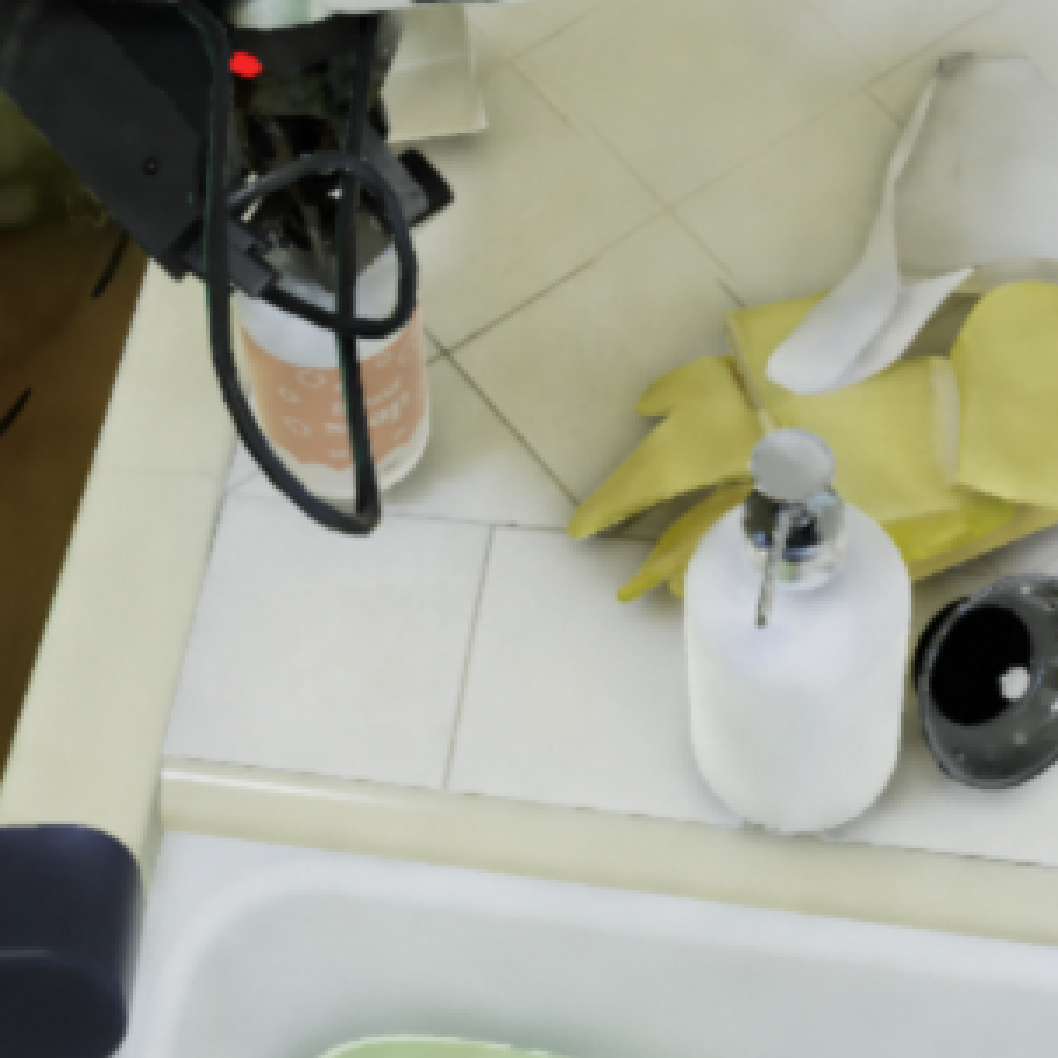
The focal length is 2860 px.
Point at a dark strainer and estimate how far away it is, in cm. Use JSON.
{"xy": [982, 668], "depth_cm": 102.1}
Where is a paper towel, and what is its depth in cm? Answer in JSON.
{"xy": [979, 162], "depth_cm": 118.3}
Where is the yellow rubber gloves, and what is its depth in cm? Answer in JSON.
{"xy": [1056, 417], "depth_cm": 106.0}
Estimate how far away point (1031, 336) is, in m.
1.08
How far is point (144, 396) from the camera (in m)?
1.16
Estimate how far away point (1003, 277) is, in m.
1.10
